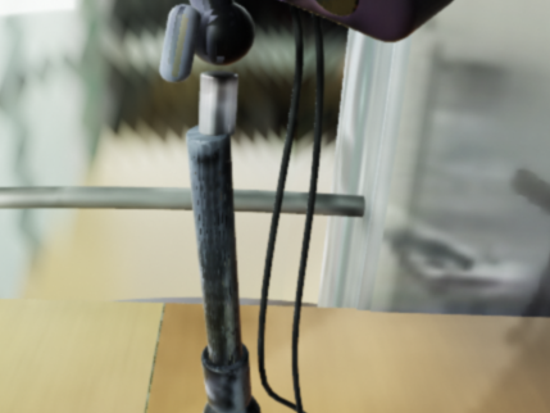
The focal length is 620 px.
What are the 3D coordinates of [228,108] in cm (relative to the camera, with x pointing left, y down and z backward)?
(1.8, -3.9, -24.2)

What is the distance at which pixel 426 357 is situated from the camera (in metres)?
0.93

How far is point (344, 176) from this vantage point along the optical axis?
1235 mm

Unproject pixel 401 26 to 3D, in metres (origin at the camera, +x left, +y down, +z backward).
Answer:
(-0.038, -0.055, -0.180)

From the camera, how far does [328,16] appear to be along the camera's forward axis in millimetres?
199

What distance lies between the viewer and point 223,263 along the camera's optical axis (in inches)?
10.77

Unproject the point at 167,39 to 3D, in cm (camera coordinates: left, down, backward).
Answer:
(3.9, -6.1, -21.7)

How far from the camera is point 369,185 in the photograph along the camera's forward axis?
1.01 metres

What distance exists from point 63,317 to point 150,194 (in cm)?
24.9

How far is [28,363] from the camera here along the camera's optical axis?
0.84 metres

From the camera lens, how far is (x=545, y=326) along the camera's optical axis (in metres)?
1.04

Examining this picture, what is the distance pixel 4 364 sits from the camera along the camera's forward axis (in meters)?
0.83

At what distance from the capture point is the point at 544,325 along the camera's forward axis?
104.8cm
